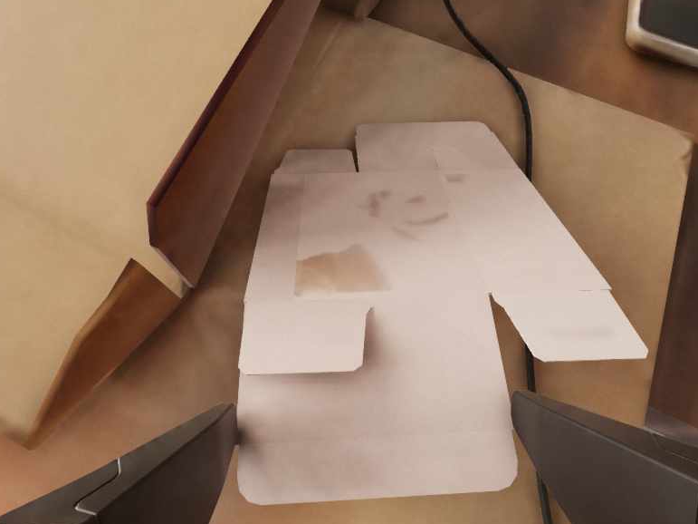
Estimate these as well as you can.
How much extra distance from the camera does the spot at column 429, row 153 have compared with the flattened small box located at column 391, row 288?
a: 0.13 meters
b: 0.07 meters
c: 0.04 meters
d: 0.23 meters
b: 0.07 meters
Compare the spot at column 635, row 321 with the spot at column 362, row 393: which one is closer to the camera?
a: the spot at column 635, row 321
b: the spot at column 362, row 393
b: the spot at column 362, row 393
Nearer to camera: the black cable located at column 529, row 148, or the spot at column 210, row 48?
a: the black cable located at column 529, row 148
b: the spot at column 210, row 48
b: the spot at column 210, row 48
